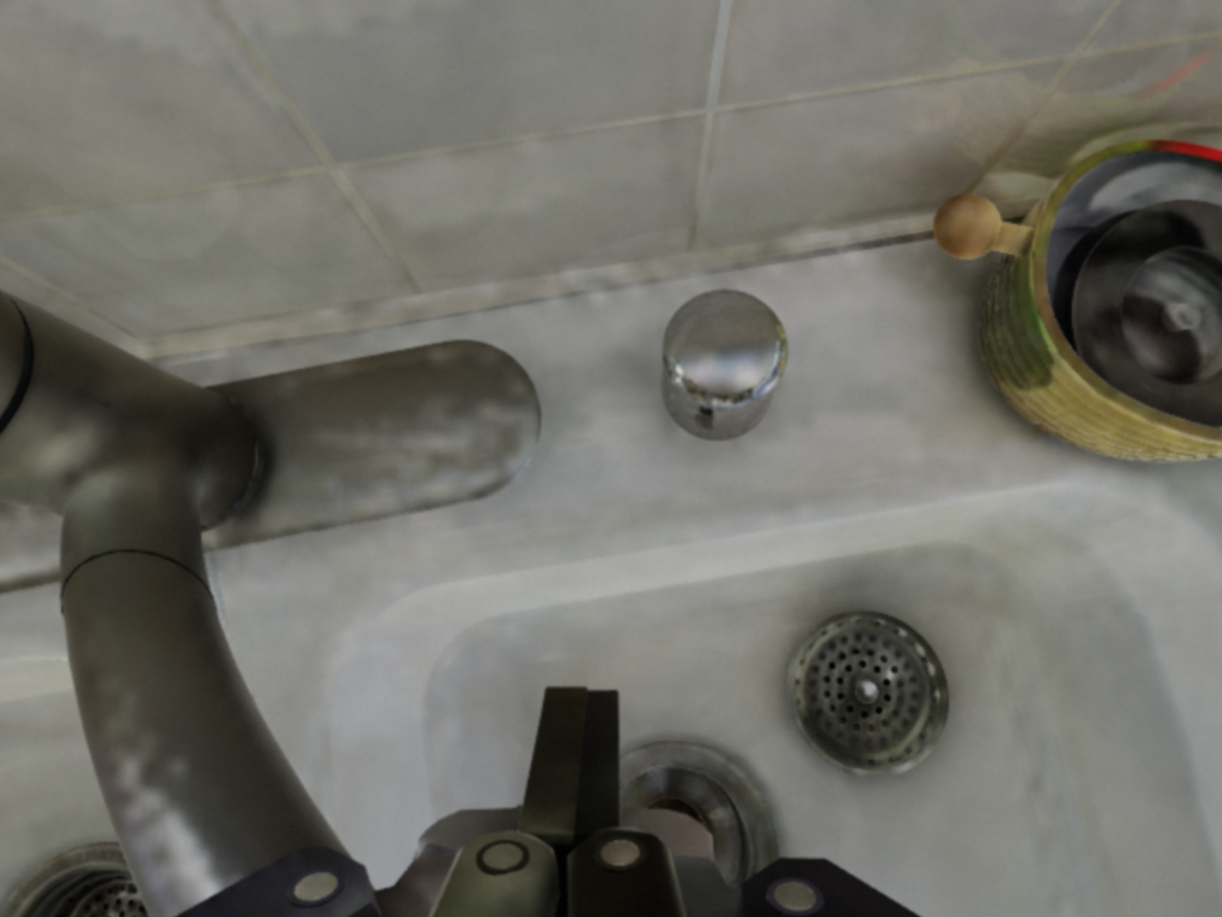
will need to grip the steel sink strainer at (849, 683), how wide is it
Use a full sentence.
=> The steel sink strainer at (849, 683) is approximately 8.3 cm in width.
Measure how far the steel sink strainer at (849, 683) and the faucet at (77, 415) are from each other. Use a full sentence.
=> The Euclidean distance from the steel sink strainer at (849, 683) to the faucet at (77, 415) measures 41.9 cm.
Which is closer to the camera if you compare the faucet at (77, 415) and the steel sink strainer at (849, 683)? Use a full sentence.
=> Comparing the faucet at (77, 415) with the steel sink strainer at (849, 683), the nearer to the camera is the faucet.
